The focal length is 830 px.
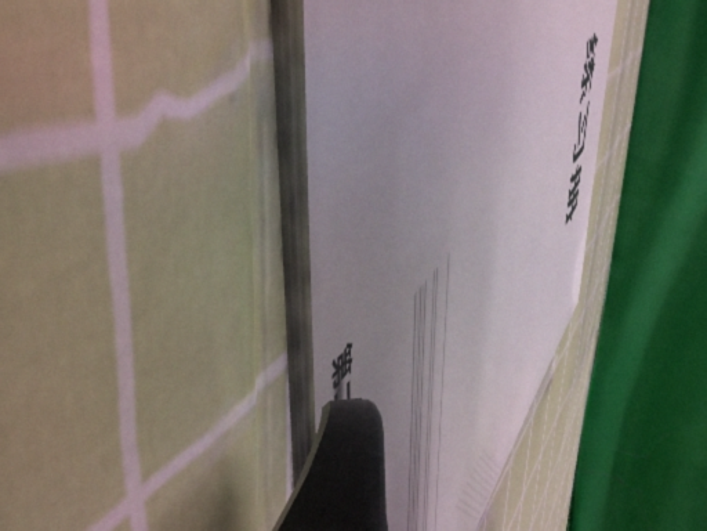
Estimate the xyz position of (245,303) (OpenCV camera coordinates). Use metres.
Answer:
(-0.015, 0.005, 0.117)

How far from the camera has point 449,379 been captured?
0.694 feet

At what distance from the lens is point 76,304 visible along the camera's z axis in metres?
0.09

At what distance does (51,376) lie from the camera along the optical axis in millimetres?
83

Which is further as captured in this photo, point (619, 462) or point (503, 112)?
point (619, 462)

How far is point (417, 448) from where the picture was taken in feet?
0.64

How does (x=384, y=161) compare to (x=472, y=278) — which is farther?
(x=472, y=278)

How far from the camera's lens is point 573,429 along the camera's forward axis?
0.57 metres

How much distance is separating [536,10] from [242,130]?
0.469 ft

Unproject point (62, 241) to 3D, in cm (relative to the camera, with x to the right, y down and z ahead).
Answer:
(-2.9, -0.2, 8.1)

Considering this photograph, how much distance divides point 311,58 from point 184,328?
4.0cm

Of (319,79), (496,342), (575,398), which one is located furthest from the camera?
(575,398)

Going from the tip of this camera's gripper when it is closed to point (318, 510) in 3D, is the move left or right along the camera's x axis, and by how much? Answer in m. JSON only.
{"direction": "left", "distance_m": 0.036}

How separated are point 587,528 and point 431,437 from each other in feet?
1.68

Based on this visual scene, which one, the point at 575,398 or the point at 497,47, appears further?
the point at 575,398

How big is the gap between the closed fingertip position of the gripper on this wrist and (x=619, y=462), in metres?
0.56

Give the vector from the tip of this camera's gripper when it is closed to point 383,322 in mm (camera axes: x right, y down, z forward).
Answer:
(-27, -14, 40)

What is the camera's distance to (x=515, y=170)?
0.24 metres

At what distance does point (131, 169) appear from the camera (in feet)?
0.29

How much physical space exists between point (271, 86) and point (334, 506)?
0.191 ft

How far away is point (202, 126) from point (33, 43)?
28 mm

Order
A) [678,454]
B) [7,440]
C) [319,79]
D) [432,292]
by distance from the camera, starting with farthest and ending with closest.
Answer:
[678,454] → [432,292] → [319,79] → [7,440]

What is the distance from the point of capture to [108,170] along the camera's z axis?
3.35 inches

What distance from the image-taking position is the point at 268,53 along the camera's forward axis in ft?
0.36

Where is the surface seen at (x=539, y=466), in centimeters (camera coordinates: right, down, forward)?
(9.9, 10.7, 44.0)

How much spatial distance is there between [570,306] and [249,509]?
297 mm

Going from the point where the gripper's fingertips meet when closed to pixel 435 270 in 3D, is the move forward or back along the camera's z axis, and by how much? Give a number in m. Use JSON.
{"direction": "forward", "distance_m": 0.065}
